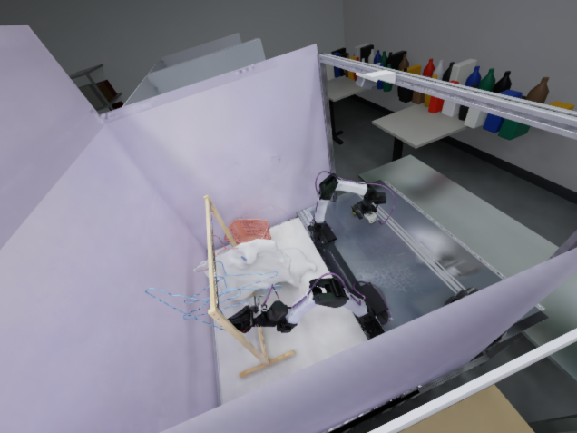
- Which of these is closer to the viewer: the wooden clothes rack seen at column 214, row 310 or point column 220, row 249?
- the wooden clothes rack seen at column 214, row 310
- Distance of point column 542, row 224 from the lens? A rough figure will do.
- Looks like 2.1 meters.
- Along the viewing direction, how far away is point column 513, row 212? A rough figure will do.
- It's roughly 2.2 meters from the lens.
